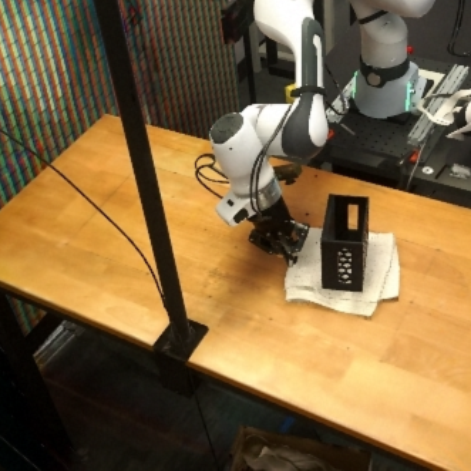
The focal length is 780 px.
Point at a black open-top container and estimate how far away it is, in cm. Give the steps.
Position in the image: (335, 228)
Opposite edges: (340, 290), (348, 195)
Span in the image = sqrt((348 - 340)**2 + (290 - 195)**2) = 95 px
Actual span ~ 18.6 cm
Distance from the camera = focal length * actual span / span in the image = 780 * 18.6 / 95 = 152.7 cm
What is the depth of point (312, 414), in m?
1.33
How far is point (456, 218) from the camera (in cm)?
164.3
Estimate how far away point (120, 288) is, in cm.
161.0
